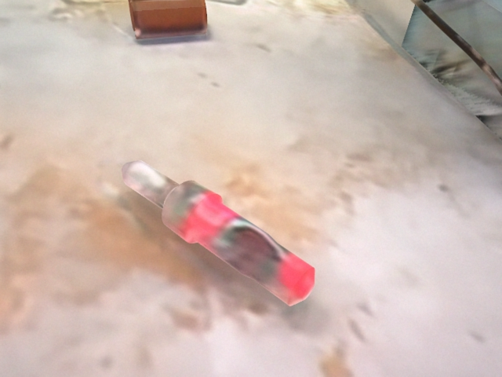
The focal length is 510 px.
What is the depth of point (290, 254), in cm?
39.8
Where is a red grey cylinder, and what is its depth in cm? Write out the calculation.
Location: (252, 247)
Opposite edges: (204, 247), (230, 208)
Span in the image = sqrt((230 - 204)^2 + (247 - 208)^2) = 47 px
True span ≈ 3.8 cm
Distance = focal length * true span / span in the image = 510 * 3.8 / 47 = 41.2 cm
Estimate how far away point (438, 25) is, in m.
0.647
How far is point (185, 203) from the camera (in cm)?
42.5
